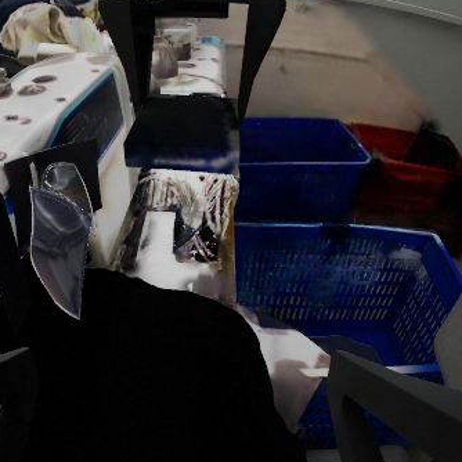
Measured along its longest side, the translucent curved sheet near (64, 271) is about 0.113 m.
Of the translucent curved sheet and the blue plastic crate near (400, 242), the one nearer the lens is the translucent curved sheet.
The depth at the dark rectangular block is 0.207 m.
